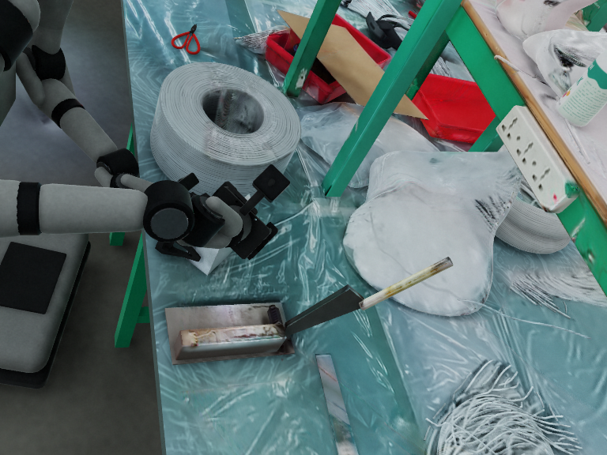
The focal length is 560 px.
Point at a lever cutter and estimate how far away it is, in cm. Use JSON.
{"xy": [191, 335], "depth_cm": 92.1}
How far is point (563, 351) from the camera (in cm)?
130.8
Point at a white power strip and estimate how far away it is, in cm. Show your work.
Pixel: (522, 135)
Edge pixels: (520, 170), (554, 148)
Size in the image = sqrt((554 - 520)^2 + (170 - 148)^2) = 40 px
Real size ≈ 5.4 cm
Distance = focal length * real size / size in the image = 560 * 5.4 / 40 = 75.6 cm
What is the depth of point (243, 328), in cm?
96.5
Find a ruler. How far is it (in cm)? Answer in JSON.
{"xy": [331, 390], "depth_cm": 101.7}
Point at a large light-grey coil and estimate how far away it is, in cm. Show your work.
Pixel: (284, 129)
Edge pixels: (160, 88), (293, 154)
Size in the image = sqrt((293 - 160)^2 + (154 - 88)^2) = 148 px
Real size ≈ 30.4 cm
Distance = focal length * real size / size in the image = 560 * 30.4 / 148 = 115.0 cm
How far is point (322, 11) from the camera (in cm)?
135.3
